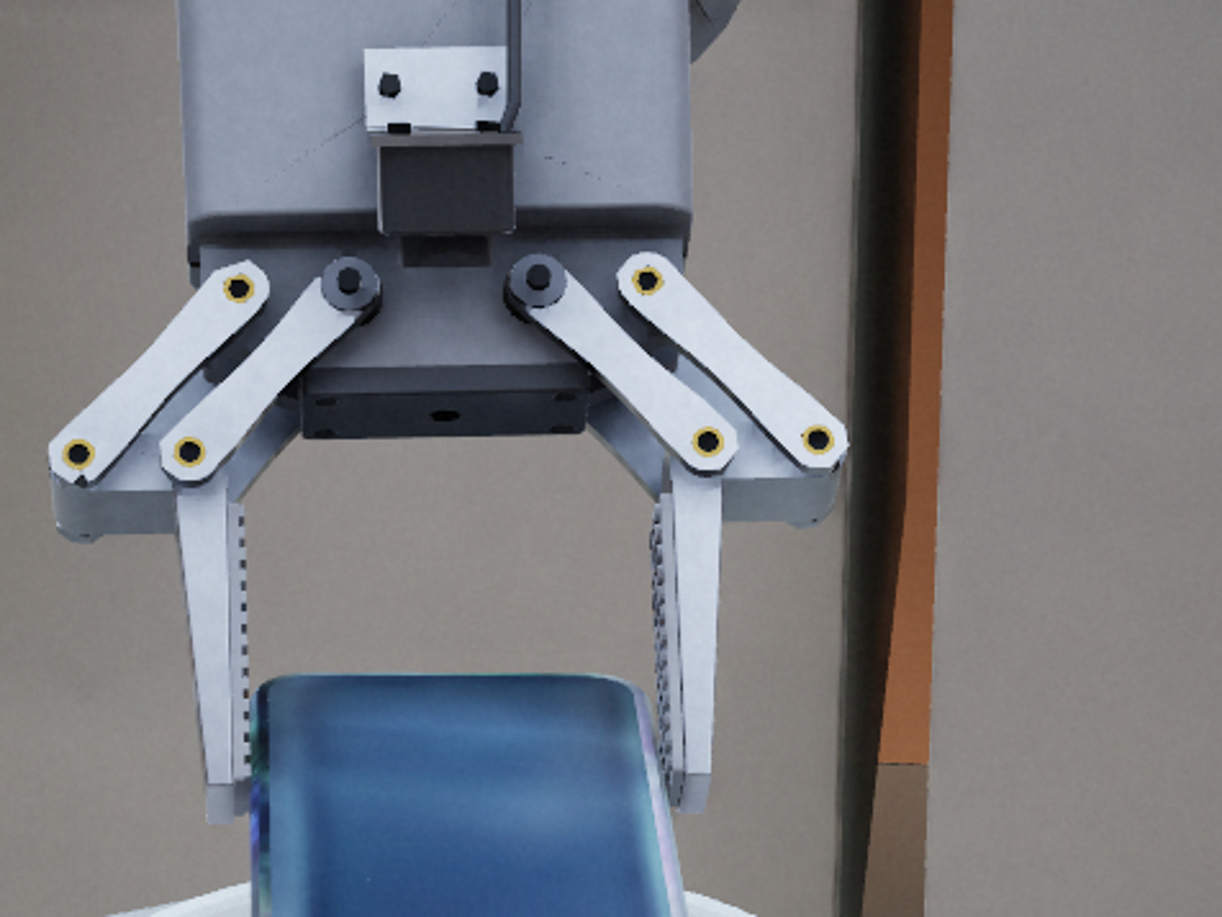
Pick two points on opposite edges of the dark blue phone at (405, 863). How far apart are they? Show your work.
Actual span: about 7.6 cm
Opposite edges: (249, 863), (679, 863)
Span in the image = 679 - 249 = 430 px
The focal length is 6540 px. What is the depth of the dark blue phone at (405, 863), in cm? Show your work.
Depth = focal length * actual span / span in the image = 6540 * 7.6 / 430 = 115.6 cm
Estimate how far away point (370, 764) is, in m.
1.185
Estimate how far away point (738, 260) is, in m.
2.451
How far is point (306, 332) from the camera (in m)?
1.197
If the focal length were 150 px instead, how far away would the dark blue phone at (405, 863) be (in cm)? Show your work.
Depth = focal length * actual span / span in the image = 150 * 7.6 / 430 = 2.7 cm
